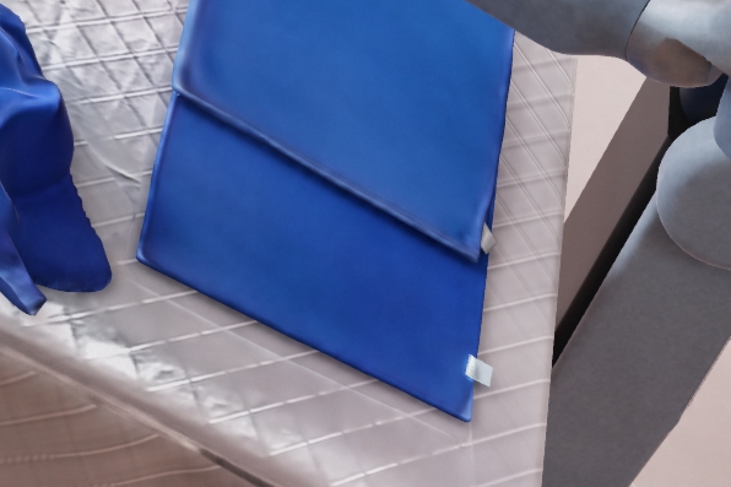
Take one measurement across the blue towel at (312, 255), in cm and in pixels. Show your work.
Actual span ≈ 29.3 cm
Endpoints: (152, 173), (479, 341)
Apparent span = √((479 - 152)² + (341 - 173)²) = 368 px
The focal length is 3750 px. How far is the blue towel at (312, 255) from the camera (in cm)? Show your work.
Depth = focal length × actual span / apparent span = 3750 × 29.3 / 368 = 298.6 cm
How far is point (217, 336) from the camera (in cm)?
275.1
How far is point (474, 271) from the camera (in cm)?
295.9
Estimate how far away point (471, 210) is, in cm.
299.1
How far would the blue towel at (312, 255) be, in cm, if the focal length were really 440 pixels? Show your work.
Depth = focal length × actual span / apparent span = 440 × 29.3 / 368 = 35.0 cm
